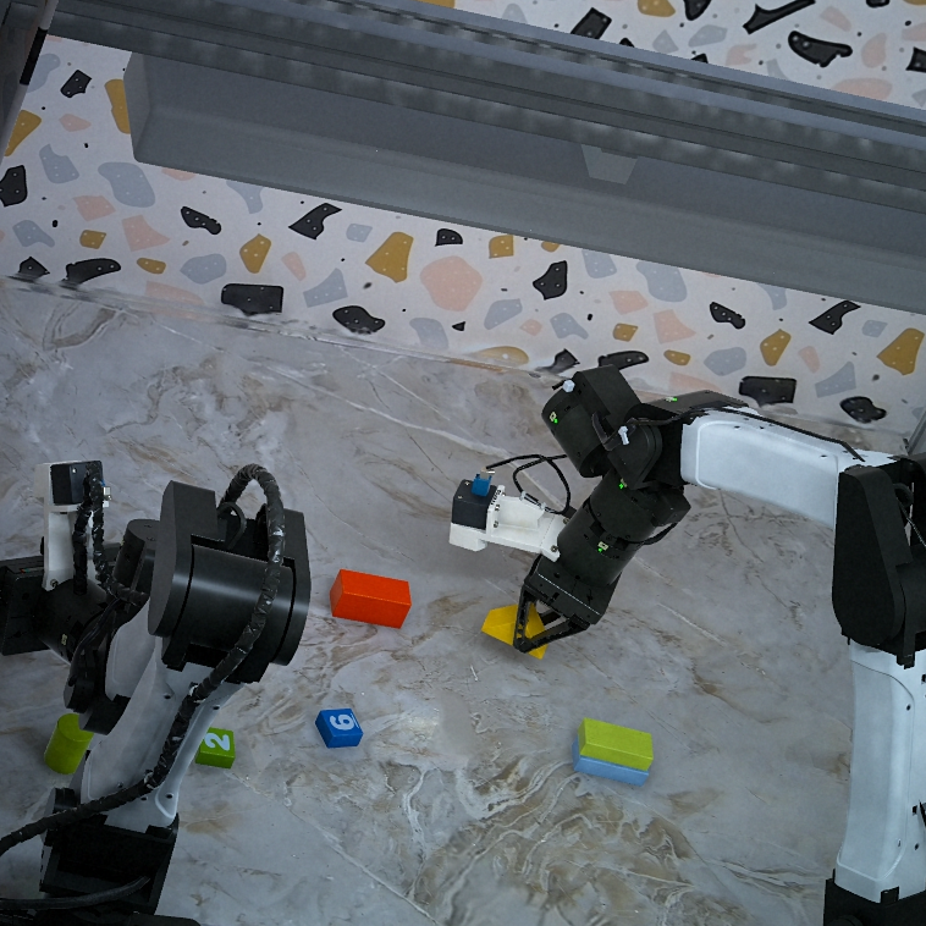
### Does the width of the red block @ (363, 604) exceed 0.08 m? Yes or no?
No.

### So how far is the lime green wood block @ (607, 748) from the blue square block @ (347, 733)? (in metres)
Measured point to point, the lime green wood block @ (607, 748) and the blue square block @ (347, 733) are 0.22 m apart.

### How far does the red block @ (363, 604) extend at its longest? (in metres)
The longest side of the red block @ (363, 604) is approximately 0.07 m.

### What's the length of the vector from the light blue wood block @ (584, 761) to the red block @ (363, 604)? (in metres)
In the real scene, the light blue wood block @ (584, 761) and the red block @ (363, 604) are separated by 0.22 m, point to point.

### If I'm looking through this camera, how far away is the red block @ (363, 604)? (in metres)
The photo places the red block @ (363, 604) at a depth of 3.11 m.

